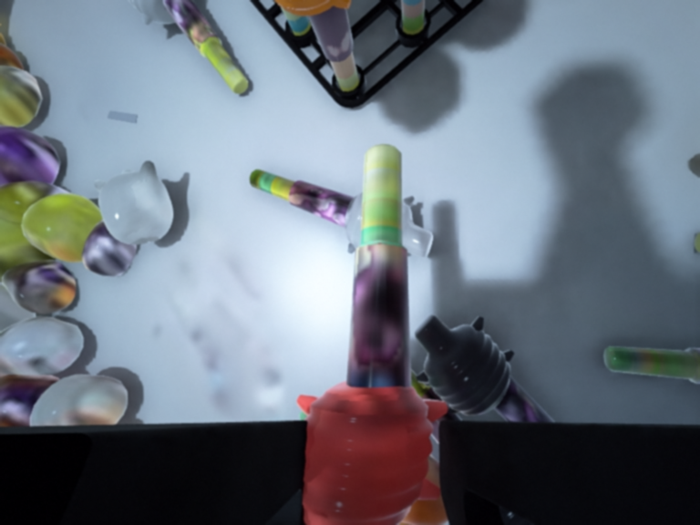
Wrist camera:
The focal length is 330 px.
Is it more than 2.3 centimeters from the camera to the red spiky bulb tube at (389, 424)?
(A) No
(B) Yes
B
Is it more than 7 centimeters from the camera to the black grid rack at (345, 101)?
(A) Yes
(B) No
A
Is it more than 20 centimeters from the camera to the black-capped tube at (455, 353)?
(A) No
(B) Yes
A
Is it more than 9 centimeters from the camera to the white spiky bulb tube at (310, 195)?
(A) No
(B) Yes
B
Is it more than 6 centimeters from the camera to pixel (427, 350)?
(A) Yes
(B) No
A
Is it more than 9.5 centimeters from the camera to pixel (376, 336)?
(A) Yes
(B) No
B
